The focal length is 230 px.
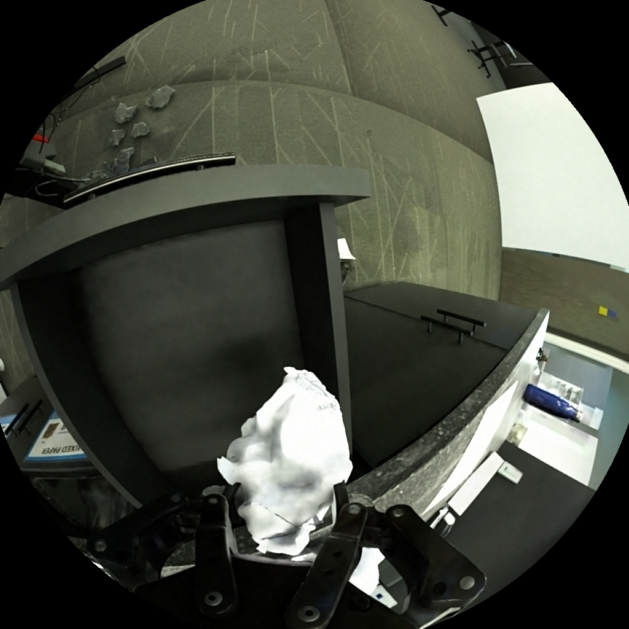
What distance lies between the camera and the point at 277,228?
226 millimetres

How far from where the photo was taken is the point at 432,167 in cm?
124.5

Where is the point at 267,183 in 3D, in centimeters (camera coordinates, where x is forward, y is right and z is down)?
(11.0, -2.6, -7.2)

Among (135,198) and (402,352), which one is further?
(402,352)

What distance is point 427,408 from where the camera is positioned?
11.62 inches

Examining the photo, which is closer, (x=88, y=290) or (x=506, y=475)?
(x=88, y=290)

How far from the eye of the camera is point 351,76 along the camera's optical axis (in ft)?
2.754

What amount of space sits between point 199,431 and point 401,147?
1.625 meters

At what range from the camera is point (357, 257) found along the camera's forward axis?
3.679ft

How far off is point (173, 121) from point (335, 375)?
1.123 meters

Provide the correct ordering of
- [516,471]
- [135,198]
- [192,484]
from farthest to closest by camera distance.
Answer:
[516,471], [192,484], [135,198]

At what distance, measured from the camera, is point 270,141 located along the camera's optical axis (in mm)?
796

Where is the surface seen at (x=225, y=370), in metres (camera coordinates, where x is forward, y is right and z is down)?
(0.236, -0.098, 0.061)

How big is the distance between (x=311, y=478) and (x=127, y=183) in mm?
236

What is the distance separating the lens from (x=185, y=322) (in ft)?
0.674

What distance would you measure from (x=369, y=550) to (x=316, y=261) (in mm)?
276

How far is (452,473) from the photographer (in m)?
0.283
